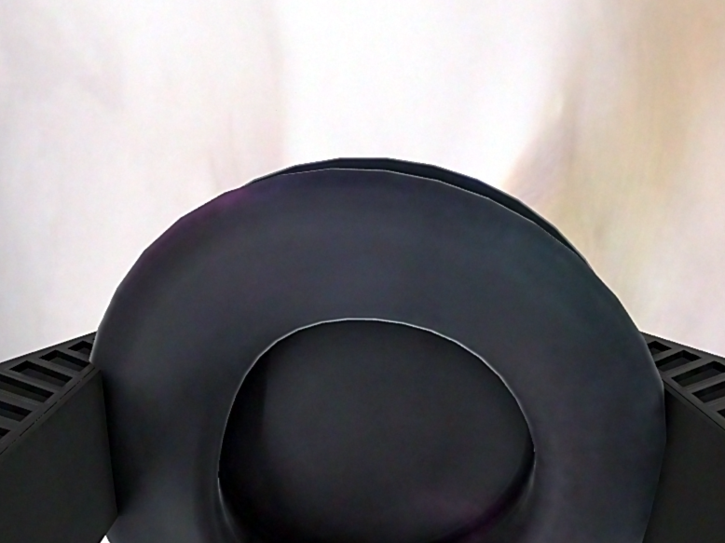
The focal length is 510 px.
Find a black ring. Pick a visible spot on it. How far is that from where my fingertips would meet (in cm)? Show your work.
Where the fingertips would meet: at (365, 356), depth ≈ 11.5 cm
Black ring: at (346, 316), depth ≈ 7.6 cm
Forward = object depth - fingertip depth = 7.6 - 11.5 = -3.9 cm
Right of the fingertips ≈ -0.4 cm
Down from the fingertips ≈ -1.1 cm
Straight-line distance = sqrt(forward^2 + right^2 + down^2) = sqrt((-3.9)^2 + (-0.4)^2 + (-1.1)^2) = 4.1 cm
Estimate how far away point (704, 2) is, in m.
0.204
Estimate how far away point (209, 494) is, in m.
0.083
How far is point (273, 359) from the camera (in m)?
0.094
